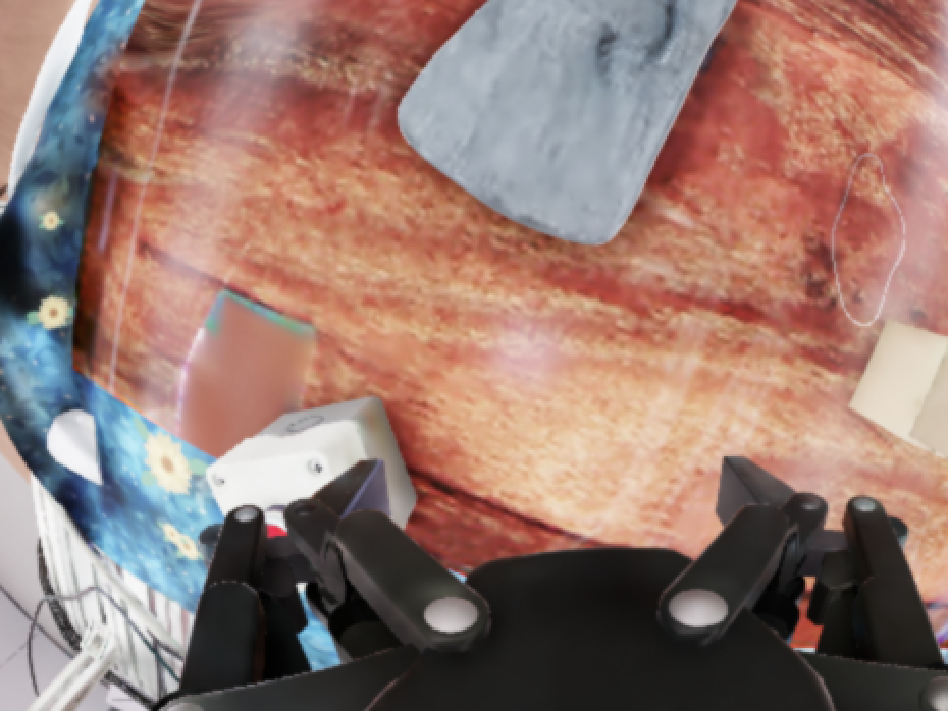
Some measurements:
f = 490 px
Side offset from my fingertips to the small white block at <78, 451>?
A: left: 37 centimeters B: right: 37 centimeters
A
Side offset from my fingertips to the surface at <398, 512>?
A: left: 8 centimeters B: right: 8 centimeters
A
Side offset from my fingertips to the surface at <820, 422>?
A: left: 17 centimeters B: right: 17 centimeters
B
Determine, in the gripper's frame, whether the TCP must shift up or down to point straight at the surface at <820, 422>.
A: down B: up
A
